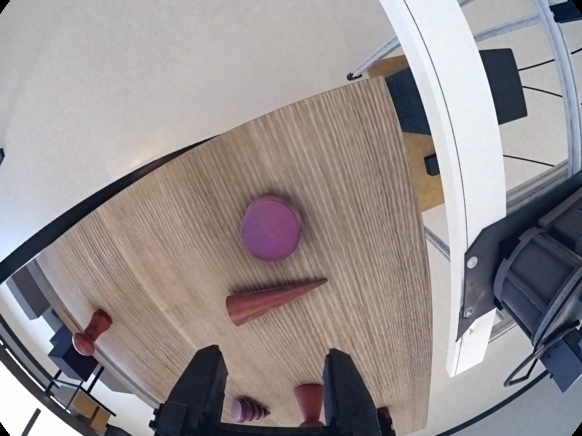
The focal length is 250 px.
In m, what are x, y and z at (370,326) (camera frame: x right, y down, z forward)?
(0.072, 0.098, 0.197)

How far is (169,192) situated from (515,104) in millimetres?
630

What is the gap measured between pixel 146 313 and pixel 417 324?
262 mm

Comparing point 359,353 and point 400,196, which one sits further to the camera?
point 359,353

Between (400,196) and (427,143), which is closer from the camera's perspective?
(400,196)

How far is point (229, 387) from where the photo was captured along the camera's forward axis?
24.1 cm

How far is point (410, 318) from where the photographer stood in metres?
0.195

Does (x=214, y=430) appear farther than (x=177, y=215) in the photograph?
No

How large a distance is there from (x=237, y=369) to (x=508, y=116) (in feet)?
2.122

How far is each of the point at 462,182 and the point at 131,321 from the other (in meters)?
0.337

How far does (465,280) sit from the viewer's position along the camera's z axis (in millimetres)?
185

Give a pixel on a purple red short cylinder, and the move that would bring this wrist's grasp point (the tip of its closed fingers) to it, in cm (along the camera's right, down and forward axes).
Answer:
(267, 235), offset (-0.5, -6.2, 3.7)

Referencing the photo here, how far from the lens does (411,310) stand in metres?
0.191

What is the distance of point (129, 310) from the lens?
0.199 m

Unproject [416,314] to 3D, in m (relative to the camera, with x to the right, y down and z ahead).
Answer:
(0.116, 0.089, 0.194)

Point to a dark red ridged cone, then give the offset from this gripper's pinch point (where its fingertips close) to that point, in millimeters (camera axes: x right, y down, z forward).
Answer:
(247, 412), offset (-44, 161, 118)

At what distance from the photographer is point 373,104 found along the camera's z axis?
133 millimetres

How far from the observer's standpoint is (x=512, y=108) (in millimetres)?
330

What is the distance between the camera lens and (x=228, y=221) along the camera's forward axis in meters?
0.162

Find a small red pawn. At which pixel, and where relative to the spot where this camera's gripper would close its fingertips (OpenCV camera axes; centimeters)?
(92, 332), offset (-19.7, 4.6, 6.7)
